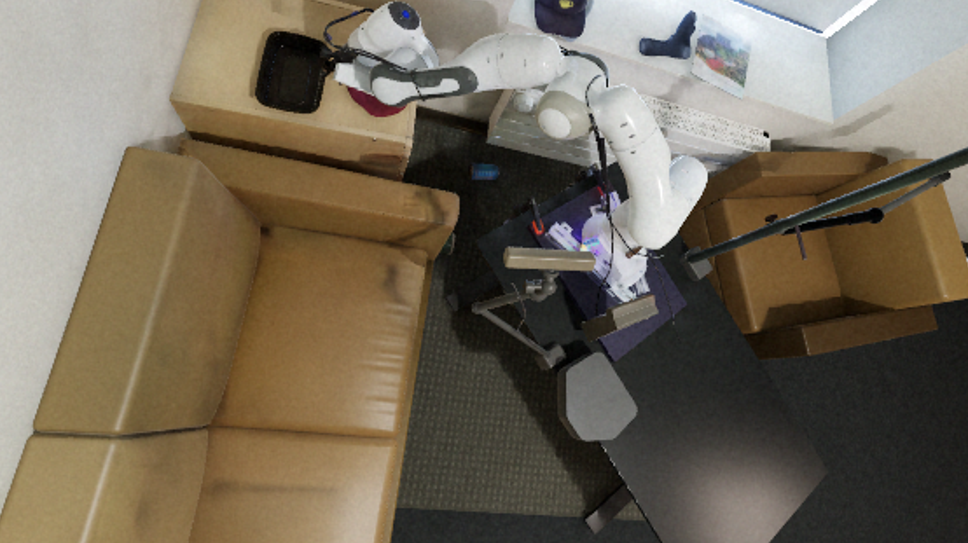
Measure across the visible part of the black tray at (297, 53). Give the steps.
Real size ~ 20.9 cm
Edges: (284, 111), (300, 35)
Size in pixels = sqrt((300 - 284)**2 + (111 - 35)**2) = 78 px
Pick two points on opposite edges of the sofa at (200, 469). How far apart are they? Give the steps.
Real size ~ 84.1 cm
Edges: (27, 437), (396, 506)
Size in pixels = sqrt((396 - 27)**2 + (506 - 437)**2) = 375 px
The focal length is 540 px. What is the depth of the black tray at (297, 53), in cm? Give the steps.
Depth = focal length * real size / size in pixels = 540 * 20.9 / 78 = 144.7 cm
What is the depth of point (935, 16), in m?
1.766
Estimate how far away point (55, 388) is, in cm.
100.5
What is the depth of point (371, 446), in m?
1.554
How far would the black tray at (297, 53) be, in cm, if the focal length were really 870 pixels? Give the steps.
Depth = focal length * real size / size in pixels = 870 * 20.9 / 78 = 233.1 cm
